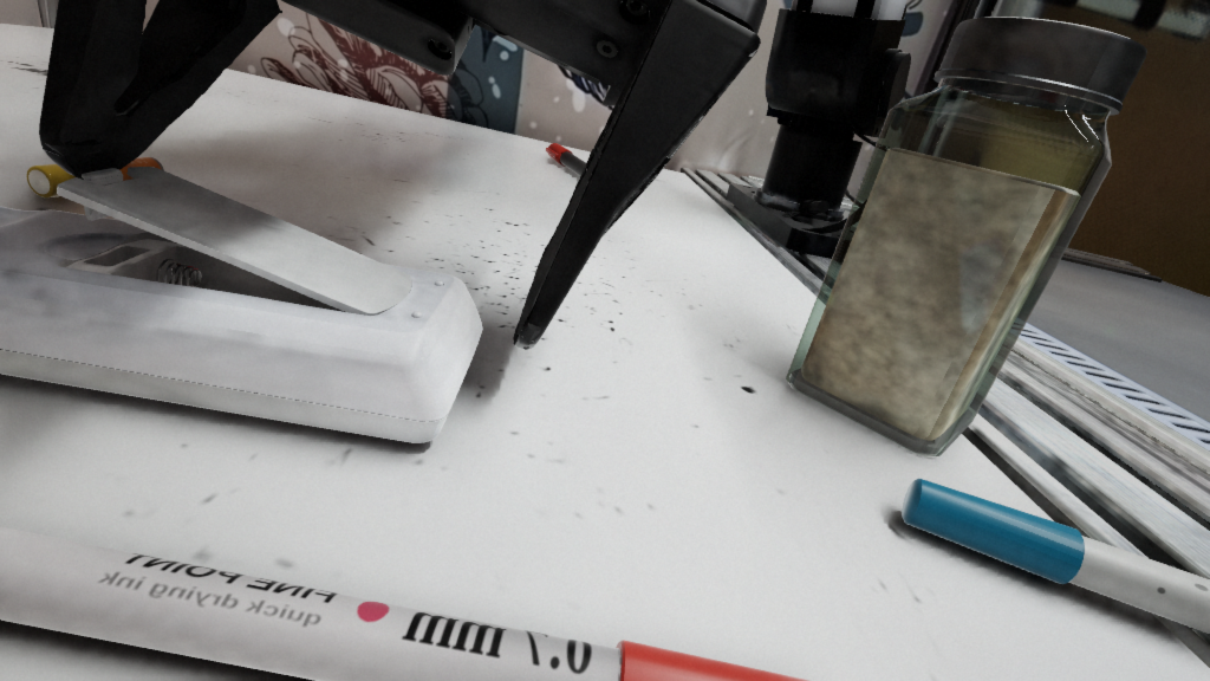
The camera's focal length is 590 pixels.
How far does the white marker at 1110,570 lie from the point of view of this shot in centimetres?
11.6
Determine the physical width of the glass jar at 873,337. Use centimetres.
5.6
How much distance separates the camera from the glass jar at 873,337 in centimetres?
16.7
How long is the glass jar at 873,337, as best you can tell in centimetres?
9.4
